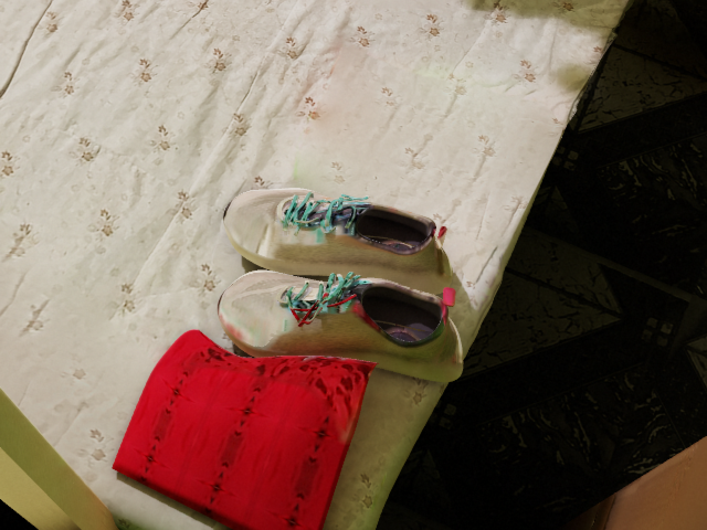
| the spot at pixel (371, 352) depth estimate | 1.22 meters |
| 3D distance between the running shoe seen at (283, 315) and the red garment seen at (209, 424) | 0.16 meters |
| the spot at pixel (152, 454) depth (from camera) | 1.18 meters |
| Distance (the spot at pixel (371, 352), the spot at pixel (303, 314)) | 0.10 meters |
| the running shoe seen at (283, 315) distance from viewpoint | 1.22 meters |
| the red garment seen at (209, 424) z distance from camera | 1.17 meters |
